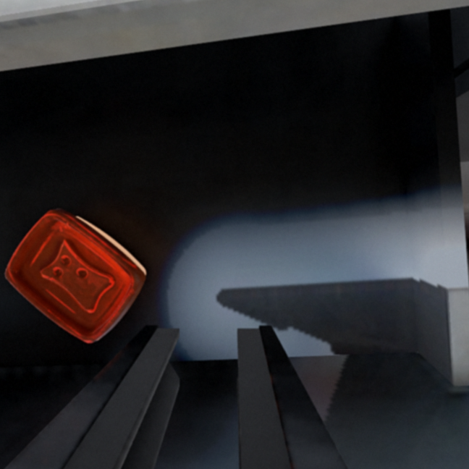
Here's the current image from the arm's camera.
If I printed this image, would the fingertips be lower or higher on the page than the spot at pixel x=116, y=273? lower
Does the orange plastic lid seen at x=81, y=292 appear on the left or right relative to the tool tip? left
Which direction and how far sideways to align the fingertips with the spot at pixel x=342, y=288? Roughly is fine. 4 in right
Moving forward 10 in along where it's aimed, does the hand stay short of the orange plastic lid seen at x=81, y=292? no
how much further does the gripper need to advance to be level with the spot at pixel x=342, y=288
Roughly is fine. around 7 in
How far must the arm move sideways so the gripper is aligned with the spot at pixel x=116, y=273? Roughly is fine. 4 in left
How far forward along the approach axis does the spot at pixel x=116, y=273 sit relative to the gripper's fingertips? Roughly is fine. around 7 in
